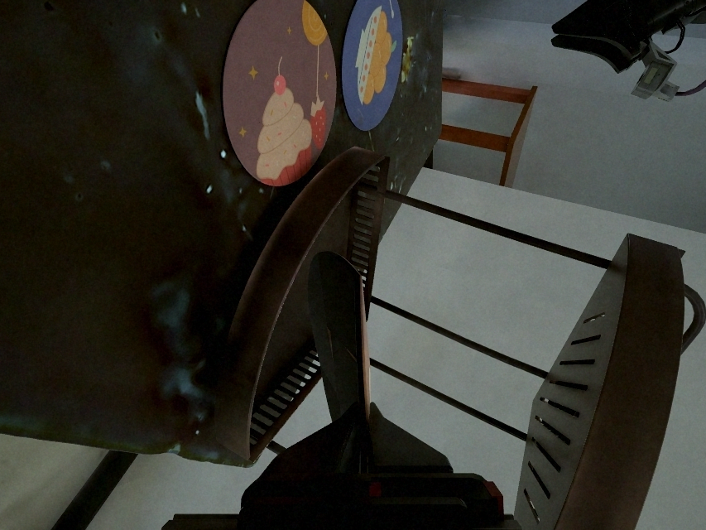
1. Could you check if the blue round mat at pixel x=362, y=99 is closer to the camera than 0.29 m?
No.
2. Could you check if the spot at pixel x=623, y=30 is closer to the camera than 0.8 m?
Yes.
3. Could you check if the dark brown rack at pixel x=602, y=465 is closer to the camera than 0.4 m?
Yes.
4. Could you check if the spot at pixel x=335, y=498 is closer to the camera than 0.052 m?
No.
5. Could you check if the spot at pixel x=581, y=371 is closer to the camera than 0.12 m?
No.
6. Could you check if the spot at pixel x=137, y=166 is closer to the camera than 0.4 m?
Yes.
